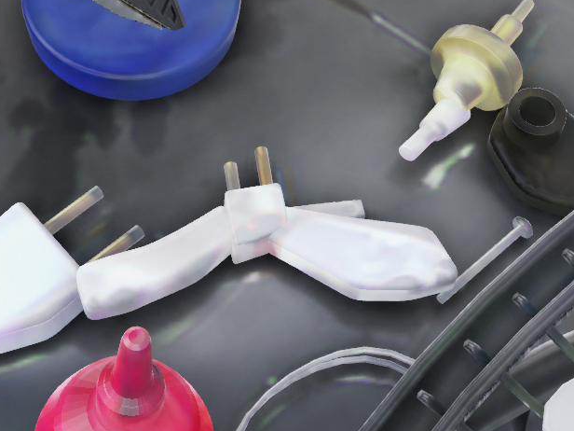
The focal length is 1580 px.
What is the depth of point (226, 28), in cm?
49.7
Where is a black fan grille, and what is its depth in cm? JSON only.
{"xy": [441, 394], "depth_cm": 33.7}
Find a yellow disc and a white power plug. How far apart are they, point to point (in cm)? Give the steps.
Yellow disc: at (464, 85), depth ≈ 48.2 cm
White power plug: at (13, 259), depth ≈ 44.1 cm
Gap in the image plane ≈ 13.9 cm
Depth gap = 48.2 - 44.1 = 4.1 cm
Total distance = √(gap in the image plane² + depth gap²) = √(13.9² + 4.1²) = 14.5 cm
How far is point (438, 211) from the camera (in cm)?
47.7
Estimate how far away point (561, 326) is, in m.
0.46
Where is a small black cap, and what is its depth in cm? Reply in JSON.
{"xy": [540, 178], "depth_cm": 47.6}
